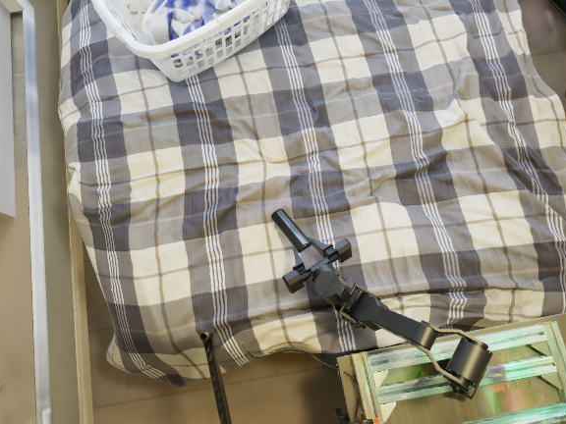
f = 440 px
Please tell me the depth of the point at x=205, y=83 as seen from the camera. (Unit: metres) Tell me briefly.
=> About 1.38 m from the camera.
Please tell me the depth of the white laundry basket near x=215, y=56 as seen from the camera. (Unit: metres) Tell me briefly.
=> About 1.34 m from the camera.
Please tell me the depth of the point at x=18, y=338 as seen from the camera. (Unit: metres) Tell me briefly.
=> About 1.51 m from the camera.
